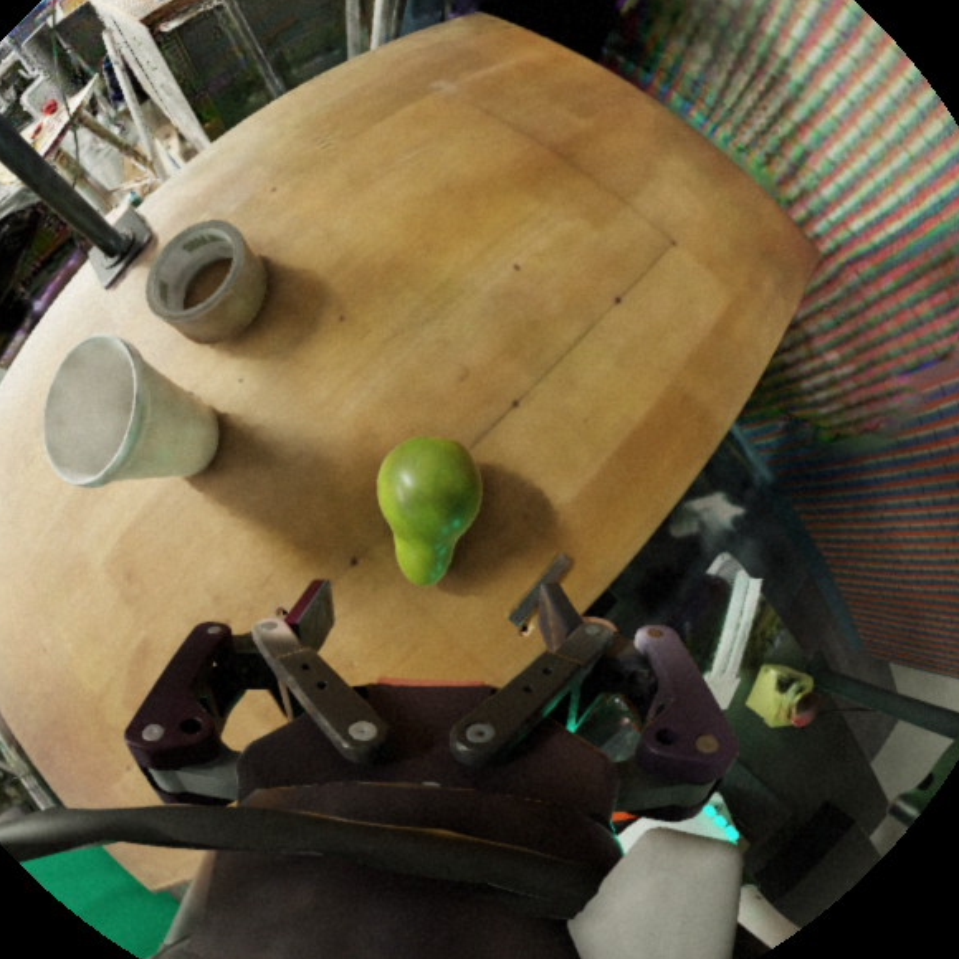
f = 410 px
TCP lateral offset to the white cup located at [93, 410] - left by 9.3 inches
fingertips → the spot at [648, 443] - 8.1 inches
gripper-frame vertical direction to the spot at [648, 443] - up
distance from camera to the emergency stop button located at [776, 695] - 11.6 inches
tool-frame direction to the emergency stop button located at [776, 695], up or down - down
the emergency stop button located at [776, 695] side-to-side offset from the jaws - right by 14.5 inches
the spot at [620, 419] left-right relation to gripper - right
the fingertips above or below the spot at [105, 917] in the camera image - above
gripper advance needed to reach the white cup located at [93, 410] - 1.8 inches
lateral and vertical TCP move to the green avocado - right by 0.2 inches and up by 1.2 inches
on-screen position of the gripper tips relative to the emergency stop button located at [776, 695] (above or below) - above
